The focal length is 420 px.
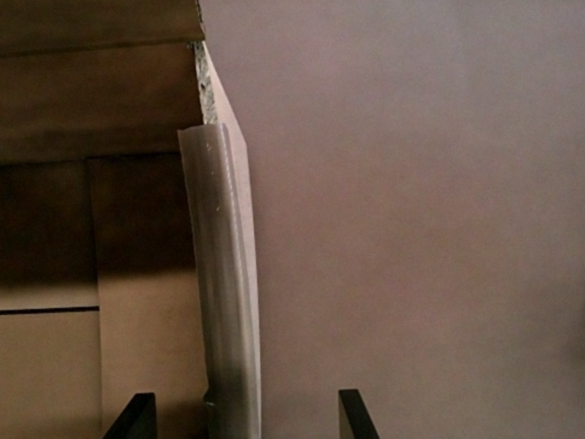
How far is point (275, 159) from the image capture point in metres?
0.313

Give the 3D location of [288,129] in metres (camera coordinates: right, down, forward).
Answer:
(-0.003, -0.067, 0.313)

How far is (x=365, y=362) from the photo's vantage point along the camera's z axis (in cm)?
32.1

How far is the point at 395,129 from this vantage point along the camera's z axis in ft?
1.034

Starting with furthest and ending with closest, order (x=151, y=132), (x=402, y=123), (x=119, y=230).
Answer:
(x=402, y=123)
(x=119, y=230)
(x=151, y=132)

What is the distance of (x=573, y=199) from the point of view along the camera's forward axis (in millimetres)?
322

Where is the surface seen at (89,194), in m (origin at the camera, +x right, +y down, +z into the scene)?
(-0.150, -0.018, 0.302)

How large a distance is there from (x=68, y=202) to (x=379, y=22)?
0.864 ft

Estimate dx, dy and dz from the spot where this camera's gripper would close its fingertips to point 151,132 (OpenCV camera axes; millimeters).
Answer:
(-58, -115, 63)

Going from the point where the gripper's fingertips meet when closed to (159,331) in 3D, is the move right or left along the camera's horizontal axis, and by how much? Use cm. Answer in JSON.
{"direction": "left", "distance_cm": 8.0}

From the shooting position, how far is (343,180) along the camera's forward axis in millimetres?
315

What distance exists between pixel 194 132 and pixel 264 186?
0.643 feet

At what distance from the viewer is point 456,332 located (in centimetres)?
32.3

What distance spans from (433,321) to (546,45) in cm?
21.6

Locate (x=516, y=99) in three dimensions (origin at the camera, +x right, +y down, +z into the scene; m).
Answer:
(0.162, -0.087, 0.317)

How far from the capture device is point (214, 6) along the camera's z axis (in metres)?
0.309

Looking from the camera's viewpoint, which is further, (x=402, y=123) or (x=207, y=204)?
(x=402, y=123)

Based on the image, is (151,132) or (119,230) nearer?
(151,132)

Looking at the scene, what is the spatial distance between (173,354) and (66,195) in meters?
0.140

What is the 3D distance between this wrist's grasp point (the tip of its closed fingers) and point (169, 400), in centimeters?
17.5

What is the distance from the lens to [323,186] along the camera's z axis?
0.315 metres

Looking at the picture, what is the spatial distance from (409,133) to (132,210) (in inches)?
8.20

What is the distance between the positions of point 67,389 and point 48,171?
16.4cm

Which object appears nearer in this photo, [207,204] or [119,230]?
[207,204]

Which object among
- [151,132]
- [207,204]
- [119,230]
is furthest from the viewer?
[119,230]

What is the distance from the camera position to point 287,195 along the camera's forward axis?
1.031ft

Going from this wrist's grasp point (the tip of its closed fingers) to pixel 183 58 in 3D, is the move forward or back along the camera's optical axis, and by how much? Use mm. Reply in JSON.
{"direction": "back", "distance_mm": 29}
